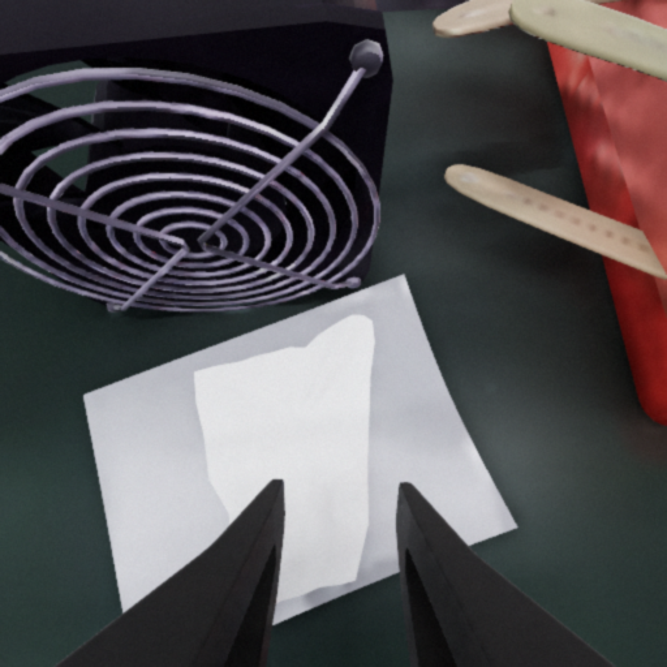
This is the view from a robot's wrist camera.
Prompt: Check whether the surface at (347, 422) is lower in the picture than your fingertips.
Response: No.

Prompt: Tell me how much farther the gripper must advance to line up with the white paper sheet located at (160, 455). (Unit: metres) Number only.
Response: 0.056

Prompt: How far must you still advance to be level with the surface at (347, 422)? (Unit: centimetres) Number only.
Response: 6.2

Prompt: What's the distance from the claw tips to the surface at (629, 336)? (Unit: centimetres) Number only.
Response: 15.0

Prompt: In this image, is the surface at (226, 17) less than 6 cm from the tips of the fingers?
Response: No.

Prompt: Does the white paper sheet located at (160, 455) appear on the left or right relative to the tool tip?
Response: left

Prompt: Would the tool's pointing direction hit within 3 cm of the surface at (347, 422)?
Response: Yes.

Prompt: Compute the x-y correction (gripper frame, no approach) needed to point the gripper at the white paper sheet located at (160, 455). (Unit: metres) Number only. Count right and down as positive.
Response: -0.074, 0.031

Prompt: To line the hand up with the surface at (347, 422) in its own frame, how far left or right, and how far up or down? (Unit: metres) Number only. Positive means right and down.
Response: 0.002, 0.018

